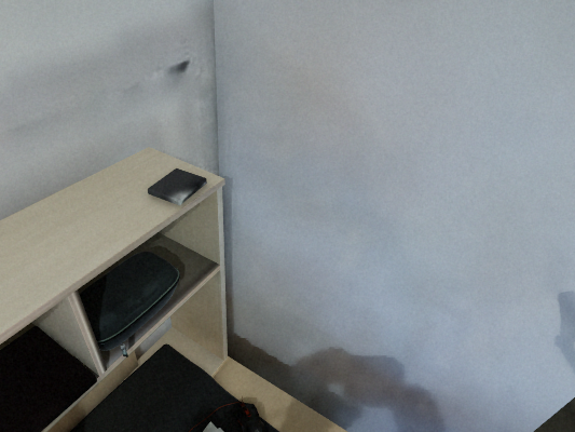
> How far does the black case at (133, 285) lie from the point of view of this shot (centimetres)?
86.5 cm
> 40 cm — is the small black flat box at (180, 188) closer than that to the camera?
No
> Camera-to-spot at pixel (426, 368) range (centimetres)?
139.8 cm
> How far is the spot at pixel (230, 239) from the small black flat box at (180, 188) (centimetres)?
75.6 cm
> Guess how far the spot at pixel (177, 105) is from the lens. Answer in centimetres.
112.5 cm
> From the camera, how far is the spot at pixel (421, 77) (centimetres)?
92.7 cm
